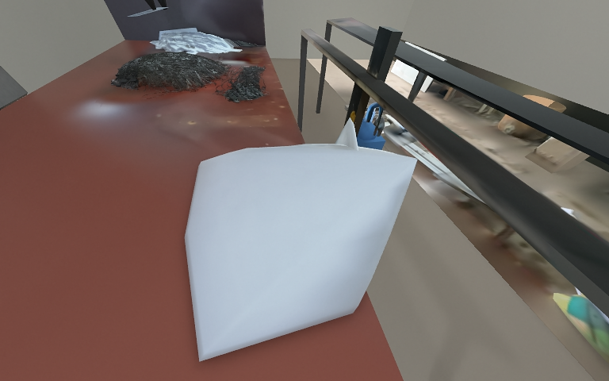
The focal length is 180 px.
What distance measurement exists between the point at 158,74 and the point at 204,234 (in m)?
0.55

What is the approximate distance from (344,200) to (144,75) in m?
0.65

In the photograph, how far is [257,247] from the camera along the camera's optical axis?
0.17m

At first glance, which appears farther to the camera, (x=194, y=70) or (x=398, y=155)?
(x=194, y=70)

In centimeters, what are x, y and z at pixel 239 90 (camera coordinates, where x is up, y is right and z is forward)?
(27.9, -17.9, 49.4)

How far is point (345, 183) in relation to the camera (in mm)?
199

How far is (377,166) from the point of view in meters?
0.21

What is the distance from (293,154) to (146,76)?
1.782ft

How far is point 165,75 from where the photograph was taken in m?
0.49

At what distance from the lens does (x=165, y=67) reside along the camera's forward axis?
50.7cm

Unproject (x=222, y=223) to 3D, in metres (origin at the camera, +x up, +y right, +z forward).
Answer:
(-0.036, -0.090, 0.194)

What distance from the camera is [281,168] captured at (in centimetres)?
22.7

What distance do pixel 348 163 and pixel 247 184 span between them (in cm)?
12.8

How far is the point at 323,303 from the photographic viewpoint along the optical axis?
0.528 feet

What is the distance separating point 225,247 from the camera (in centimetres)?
17.9

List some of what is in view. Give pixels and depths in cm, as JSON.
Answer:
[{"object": "white bag", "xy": [245, 232], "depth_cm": 18.3}]

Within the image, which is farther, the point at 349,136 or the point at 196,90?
the point at 196,90
